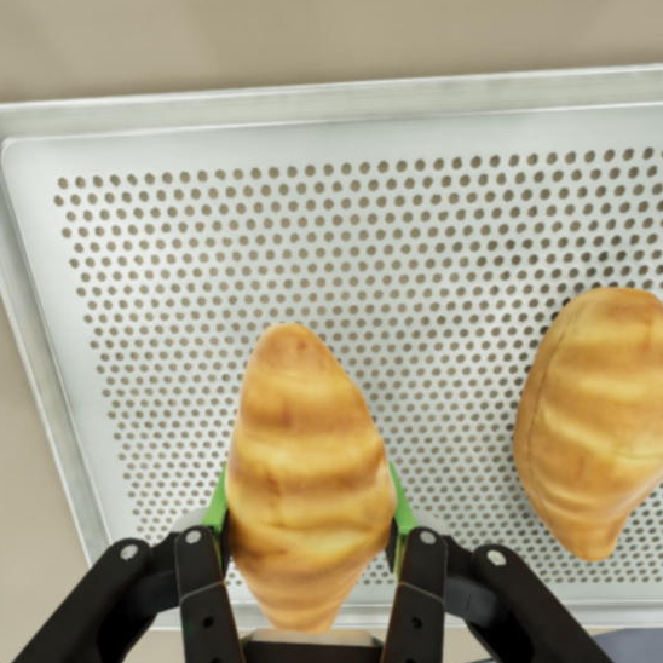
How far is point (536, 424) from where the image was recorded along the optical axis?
172mm

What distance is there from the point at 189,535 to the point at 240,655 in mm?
41

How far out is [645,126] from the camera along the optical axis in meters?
0.161

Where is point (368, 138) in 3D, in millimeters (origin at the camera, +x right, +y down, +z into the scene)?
(13, -82, 150)

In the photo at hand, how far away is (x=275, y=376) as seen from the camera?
0.100 metres

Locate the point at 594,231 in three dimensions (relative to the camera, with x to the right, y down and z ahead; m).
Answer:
(0.119, -0.043, 0.168)

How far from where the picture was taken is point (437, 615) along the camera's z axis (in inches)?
2.84

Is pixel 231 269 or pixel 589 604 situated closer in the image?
pixel 231 269

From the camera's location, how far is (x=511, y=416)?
18.7 cm

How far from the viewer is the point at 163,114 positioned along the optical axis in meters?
0.133

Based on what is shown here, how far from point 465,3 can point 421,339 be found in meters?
0.135

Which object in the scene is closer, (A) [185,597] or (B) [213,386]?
(A) [185,597]

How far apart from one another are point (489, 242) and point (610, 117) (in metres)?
0.063

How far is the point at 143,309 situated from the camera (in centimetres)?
15.4

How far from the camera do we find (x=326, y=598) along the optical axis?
11.2 centimetres

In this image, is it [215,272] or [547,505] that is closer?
[215,272]

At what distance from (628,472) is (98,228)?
0.268m
